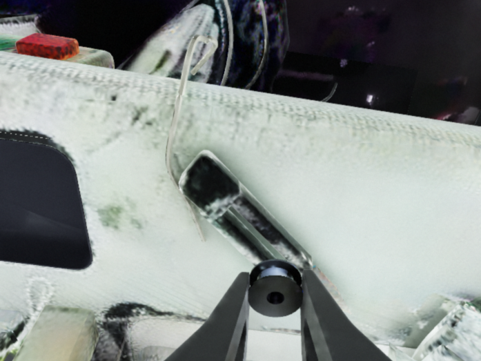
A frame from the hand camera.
How far to the side of the end effector does the red button at (36,43) lie? Round it. Tell me briefly.

0.11 m left to line up with the red button at (36,43).

How far should I advance the hand so its fingertips are level with the string at (195,70)? Round it. Tell me briefly.

Roughly 0.08 m.

Given the gripper's current pointing direction, how far ahead of the fingertips is the red button at (36,43)? Round it. Tell me briefly.

0.09 m or so.

